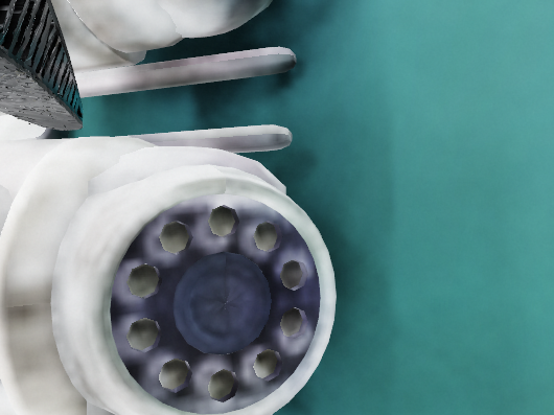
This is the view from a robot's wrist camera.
TCP to the spot at pixel [5, 129] along tool axis (cm) = 6
in-plane offset from the gripper's centerline to the spot at pixel [275, 18] (cm; count right and up as positive) = (6, 9)
wrist cam up-down from the tool axis to the spot at pixel [5, 129] (cm; positive means up) = 7
the spot at pixel [5, 129] side relative to gripper (left/right) = left
the spot at pixel [275, 18] depth from viewpoint (cm) = 21
